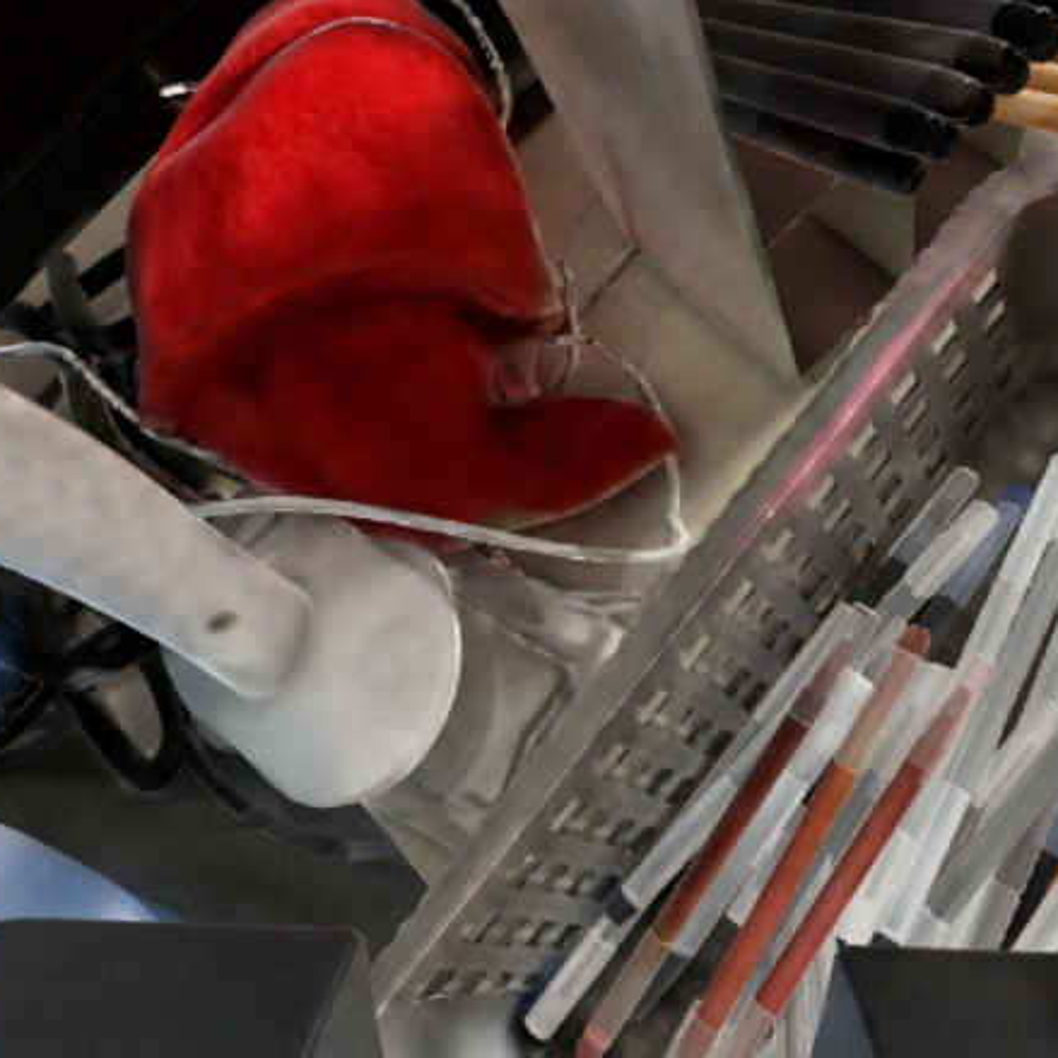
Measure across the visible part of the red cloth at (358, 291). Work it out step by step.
Actual size ~ 13.0 cm
Edges: (137, 411), (530, 199)
Size in the image = sqrt((530 - 137)**2 + (411 - 199)**2) = 447 px
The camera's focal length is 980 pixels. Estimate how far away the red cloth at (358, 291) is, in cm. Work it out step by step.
Depth = focal length * actual size / size in the image = 980 * 13.0 / 447 = 28.5 cm
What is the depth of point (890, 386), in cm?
23.9
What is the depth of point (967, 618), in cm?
27.8
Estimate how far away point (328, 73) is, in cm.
27.2
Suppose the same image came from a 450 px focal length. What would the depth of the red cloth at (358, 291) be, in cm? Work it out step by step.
Depth = focal length * actual size / size in the image = 450 * 13.0 / 447 = 13.1 cm
